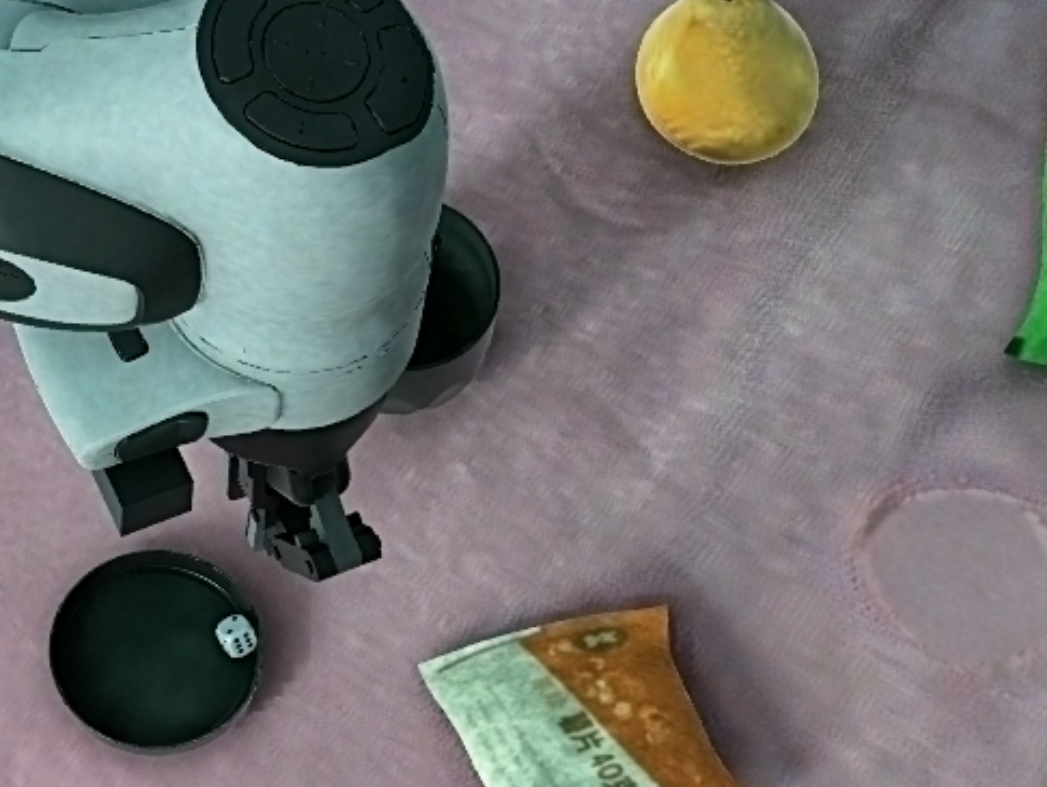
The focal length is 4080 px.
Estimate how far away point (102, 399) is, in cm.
130.0
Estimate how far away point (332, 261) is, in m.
1.220
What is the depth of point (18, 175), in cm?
119.8
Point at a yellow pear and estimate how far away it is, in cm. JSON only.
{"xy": [742, 76], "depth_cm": 163.6}
